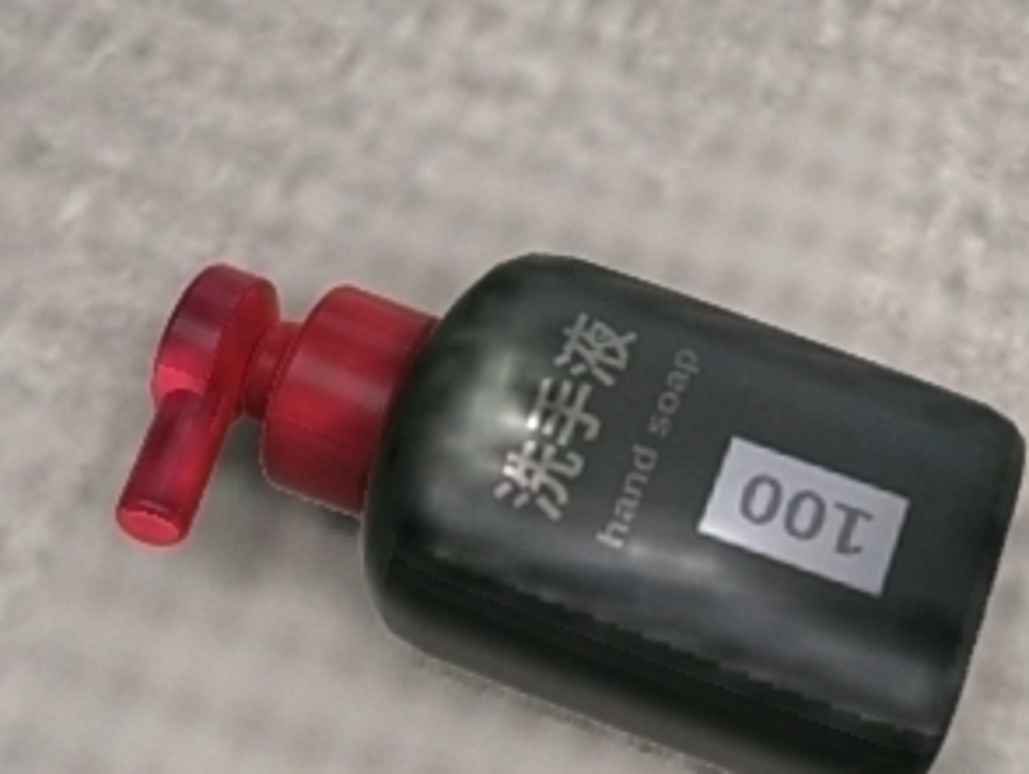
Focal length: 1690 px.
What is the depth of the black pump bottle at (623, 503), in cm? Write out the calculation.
Physical size ~ 10.0 cm
Edges: (161, 338), (979, 631)
Size in the image = sqrt((979 - 161)**2 + (631 - 338)**2) = 869 px
Distance from the camera = focal length * physical size / size in the image = 1690 * 10.0 / 869 = 19.4 cm
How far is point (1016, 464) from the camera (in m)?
0.195
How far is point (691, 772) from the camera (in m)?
0.209
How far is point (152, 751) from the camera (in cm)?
20.6
